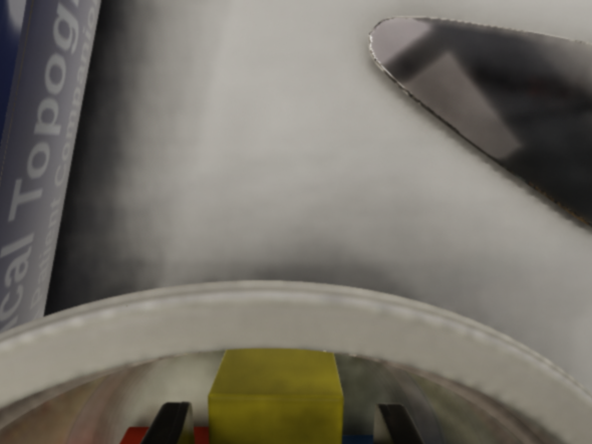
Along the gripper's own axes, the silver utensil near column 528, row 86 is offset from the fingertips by 2.5 in right, 3.3 in up and 1.0 in forward.
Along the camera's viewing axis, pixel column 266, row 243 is 4.2 in out.
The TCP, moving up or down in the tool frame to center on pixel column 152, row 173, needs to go 2.4 in up.
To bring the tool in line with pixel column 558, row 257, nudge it right.
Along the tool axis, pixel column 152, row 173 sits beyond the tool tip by 0.9 in.
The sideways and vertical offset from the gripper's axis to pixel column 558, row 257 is 3.3 in right and 1.4 in up.
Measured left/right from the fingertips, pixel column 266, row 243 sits 0.2 in left.
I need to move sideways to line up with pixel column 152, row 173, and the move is 1.4 in left.
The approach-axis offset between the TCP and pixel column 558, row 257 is 1.2 in.
